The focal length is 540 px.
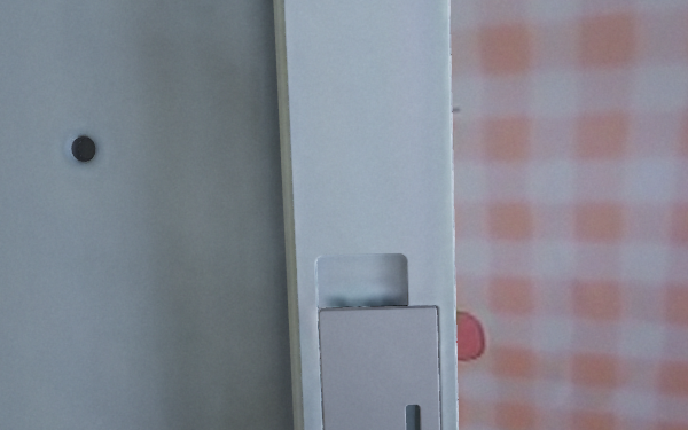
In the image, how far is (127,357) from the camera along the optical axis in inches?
3.47

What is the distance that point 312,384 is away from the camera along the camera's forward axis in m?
0.077

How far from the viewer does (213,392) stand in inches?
3.46

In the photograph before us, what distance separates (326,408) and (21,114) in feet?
0.215

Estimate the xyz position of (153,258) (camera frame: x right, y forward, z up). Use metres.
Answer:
(-0.030, 0.086, -0.007)

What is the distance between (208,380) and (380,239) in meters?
0.038

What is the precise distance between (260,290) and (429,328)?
2.8 centimetres

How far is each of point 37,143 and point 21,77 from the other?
11 mm

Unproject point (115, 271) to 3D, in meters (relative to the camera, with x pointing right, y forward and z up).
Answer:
(-0.037, 0.087, -0.009)

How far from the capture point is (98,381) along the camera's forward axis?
8.9cm

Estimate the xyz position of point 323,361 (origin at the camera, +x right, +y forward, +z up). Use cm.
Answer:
(-0.3, 7.6, -2.1)

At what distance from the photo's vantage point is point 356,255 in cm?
7.6

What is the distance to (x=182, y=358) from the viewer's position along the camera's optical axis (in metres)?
0.088

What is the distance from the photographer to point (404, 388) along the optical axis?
0.076 meters

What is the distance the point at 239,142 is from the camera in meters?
0.084

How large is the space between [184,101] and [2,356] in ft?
0.170

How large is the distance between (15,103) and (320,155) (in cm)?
5.1

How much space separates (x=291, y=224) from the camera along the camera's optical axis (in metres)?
0.076
